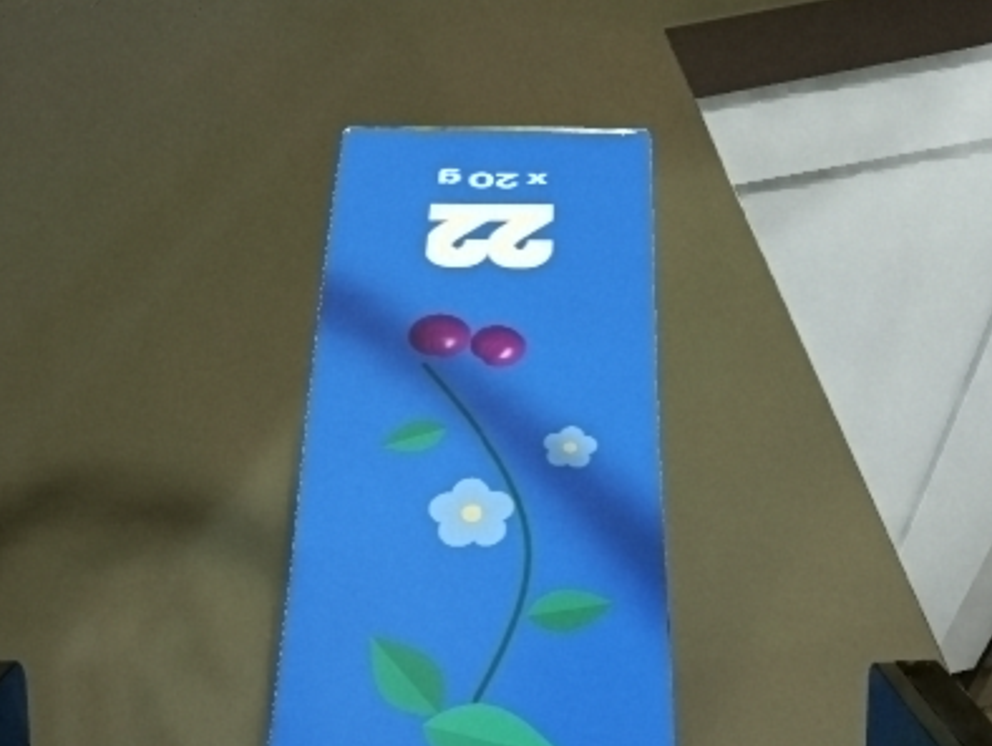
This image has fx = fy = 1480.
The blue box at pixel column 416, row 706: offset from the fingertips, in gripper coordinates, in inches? Go 0.2 in to the left, 0.5 in down and 1.5 in forward.
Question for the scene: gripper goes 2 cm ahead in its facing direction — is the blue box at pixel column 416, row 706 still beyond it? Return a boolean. true
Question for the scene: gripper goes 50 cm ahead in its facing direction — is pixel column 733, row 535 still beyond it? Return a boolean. false
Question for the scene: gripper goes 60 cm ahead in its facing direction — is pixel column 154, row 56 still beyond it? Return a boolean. false
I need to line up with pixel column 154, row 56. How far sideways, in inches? Something like 4.4 in to the left.
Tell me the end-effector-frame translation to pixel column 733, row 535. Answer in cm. Measured from the fingertips in gripper coordinates, pixel column 733, row 535 lies 7.6 cm to the right, 3.9 cm down and 24.2 cm forward.
